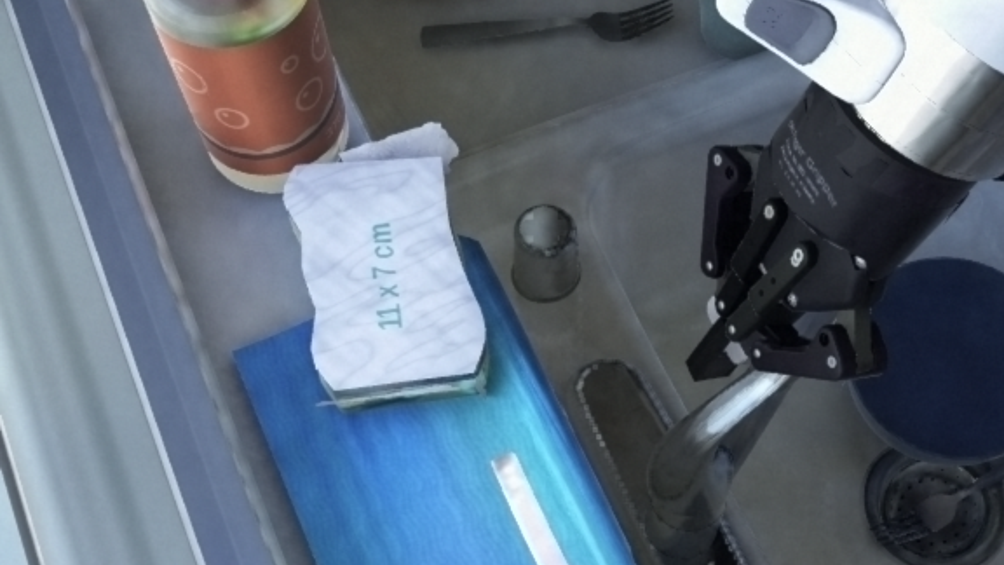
(1) Teleop here, how wide is the shiny cylinder so I can set the jaws?
Solution: 0.042 metres
